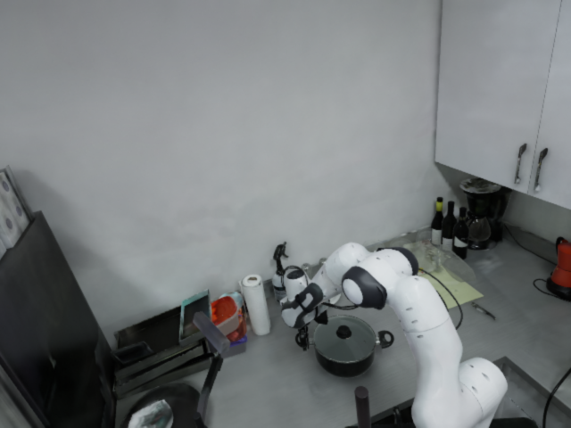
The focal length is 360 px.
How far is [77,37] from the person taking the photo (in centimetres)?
118.2

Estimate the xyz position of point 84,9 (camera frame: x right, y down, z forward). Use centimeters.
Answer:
(-66.9, -68.0, 116.1)

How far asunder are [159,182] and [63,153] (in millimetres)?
357

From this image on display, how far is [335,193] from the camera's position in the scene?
1797 mm

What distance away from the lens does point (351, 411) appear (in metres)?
1.278

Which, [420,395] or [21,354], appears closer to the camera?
[420,395]

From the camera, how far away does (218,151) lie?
59.24 inches

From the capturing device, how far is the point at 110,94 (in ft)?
4.204

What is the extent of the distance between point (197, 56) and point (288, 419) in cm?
137.0

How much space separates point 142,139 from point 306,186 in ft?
2.497

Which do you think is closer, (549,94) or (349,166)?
(549,94)

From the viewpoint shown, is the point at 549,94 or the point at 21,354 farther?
the point at 549,94

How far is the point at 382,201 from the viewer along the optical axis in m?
1.921

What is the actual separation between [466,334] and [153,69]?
5.296ft

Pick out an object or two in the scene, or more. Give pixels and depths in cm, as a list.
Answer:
- black pot (356, 367): 134.4 cm
- black coffee maker (492, 210): 193.6 cm
- glass lid (358, 334): 141.4 cm
- cabinet door (502, 146): 152.1 cm

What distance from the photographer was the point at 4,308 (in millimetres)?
905

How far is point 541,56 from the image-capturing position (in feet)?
4.199

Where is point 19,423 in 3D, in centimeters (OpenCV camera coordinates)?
(-64.6, 50.9, 84.1)
